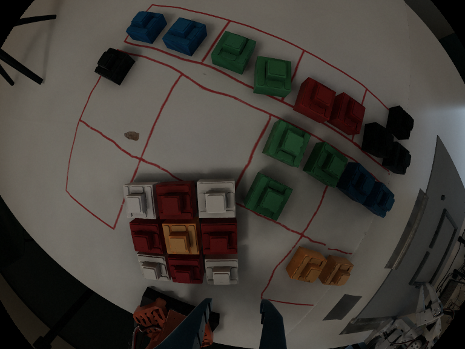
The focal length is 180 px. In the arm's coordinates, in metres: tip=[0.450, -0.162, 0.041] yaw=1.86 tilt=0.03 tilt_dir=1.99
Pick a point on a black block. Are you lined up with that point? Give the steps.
Black block: at (382, 139)
Where the gripper would land: (230, 265)
Offset right in the picture ≈ 0.160 m
Offset up in the picture ≈ 0.124 m
Picture right, in the arm's axes = (cos(yaw), sin(yaw)) = (cos(1.86), sin(1.86)) = (-0.285, 0.958)
Picture up, in the arm's axes = (-sin(yaw), cos(yaw)) = (-0.958, -0.285)
Move = offset right × picture right + offset up × picture up = 0.160 × (-0.285, 0.958) + 0.124 × (-0.958, -0.285) = (-0.164, 0.118) m
New position = tip + move = (0.450, -0.162) + (-0.164, 0.118) = (0.286, -0.044) m
Length of the move = √((-0.164)² + 0.118²) = 0.202 m
Lined up (within 0.02 m)? 0.202 ≥ 0.02, so no
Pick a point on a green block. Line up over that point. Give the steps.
Green block: at (274, 81)
Where the gripper would land: (230, 265)
Offset right in the picture ≈ 0.039 m
Offset up in the picture ≈ 0.168 m
Picture right, in the arm's axes = (cos(yaw), sin(yaw)) = (cos(1.86), sin(1.86)) = (-0.285, 0.958)
Picture up, in the arm's axes = (-sin(yaw), cos(yaw)) = (-0.958, -0.285)
Move = offset right × picture right + offset up × picture up = 0.039 × (-0.285, 0.958) + 0.168 × (-0.958, -0.285) = (-0.172, -0.011) m
New position = tip + move = (0.450, -0.162) + (-0.172, -0.011) = (0.278, -0.173) m
Length of the move = √((-0.172)² + (-0.011)²) = 0.172 m
Lined up before the move (within 0.02 m)? 0.172 ≥ 0.02, so no
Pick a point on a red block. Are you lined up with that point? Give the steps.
Red block: at (320, 104)
Where the gripper would land: (230, 265)
Offset right in the picture ≈ 0.080 m
Offset up in the picture ≈ 0.150 m
Picture right, in the arm's axes = (cos(yaw), sin(yaw)) = (cos(1.86), sin(1.86)) = (-0.285, 0.958)
Picture up, in the arm's axes = (-sin(yaw), cos(yaw)) = (-0.958, -0.285)
Move = offset right × picture right + offset up × picture up = 0.080 × (-0.285, 0.958) + 0.150 × (-0.958, -0.285) = (-0.166, 0.034) m
New position = tip + move = (0.450, -0.162) + (-0.166, 0.034) = (0.284, -0.128) m
Length of the move = √((-0.166)² + 0.034²) = 0.169 m
Lined up (within 0.02 m)? 0.169 ≥ 0.02, so no
